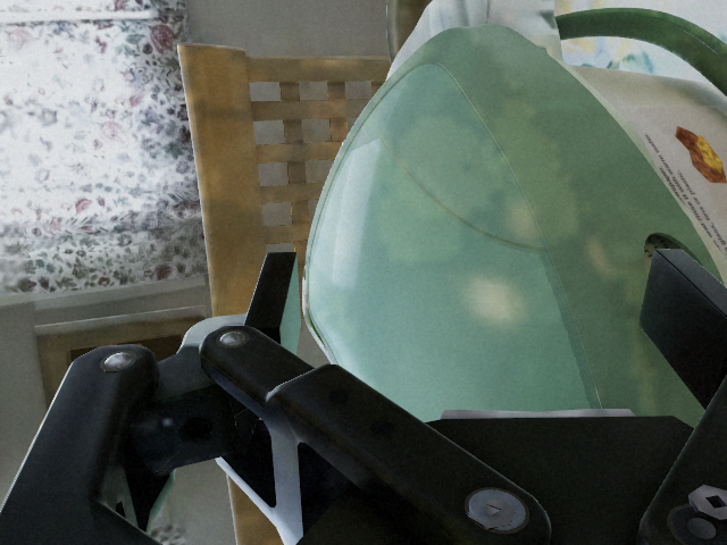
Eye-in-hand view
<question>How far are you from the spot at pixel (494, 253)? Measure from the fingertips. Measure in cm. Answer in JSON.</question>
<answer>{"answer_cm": 6.4}</answer>
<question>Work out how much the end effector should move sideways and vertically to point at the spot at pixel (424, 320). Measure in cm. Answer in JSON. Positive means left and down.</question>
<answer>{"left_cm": 0.2, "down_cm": 6.1}</answer>
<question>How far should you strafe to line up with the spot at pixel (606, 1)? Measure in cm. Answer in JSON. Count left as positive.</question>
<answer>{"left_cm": -14.2}</answer>
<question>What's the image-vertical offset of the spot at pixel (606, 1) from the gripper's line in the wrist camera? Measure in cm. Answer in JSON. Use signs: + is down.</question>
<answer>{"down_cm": -4.6}</answer>
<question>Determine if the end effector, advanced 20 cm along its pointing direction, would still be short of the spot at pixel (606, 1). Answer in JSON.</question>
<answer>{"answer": true}</answer>
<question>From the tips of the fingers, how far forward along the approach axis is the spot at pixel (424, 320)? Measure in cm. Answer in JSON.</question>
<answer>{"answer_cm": 7.5}</answer>
